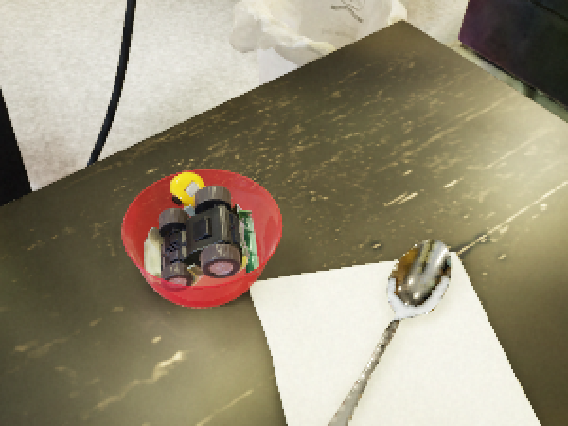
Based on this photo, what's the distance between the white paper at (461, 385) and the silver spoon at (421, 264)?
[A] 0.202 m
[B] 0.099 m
B
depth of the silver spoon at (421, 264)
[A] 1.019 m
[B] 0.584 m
B
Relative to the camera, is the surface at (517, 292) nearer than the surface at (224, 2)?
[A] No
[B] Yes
B
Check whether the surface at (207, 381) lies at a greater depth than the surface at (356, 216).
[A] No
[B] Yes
A
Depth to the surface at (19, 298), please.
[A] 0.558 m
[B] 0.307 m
A
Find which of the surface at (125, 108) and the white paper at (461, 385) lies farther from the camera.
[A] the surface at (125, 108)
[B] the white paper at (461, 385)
A
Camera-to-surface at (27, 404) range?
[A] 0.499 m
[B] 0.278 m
A
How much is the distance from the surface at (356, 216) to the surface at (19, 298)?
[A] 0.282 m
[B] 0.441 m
A
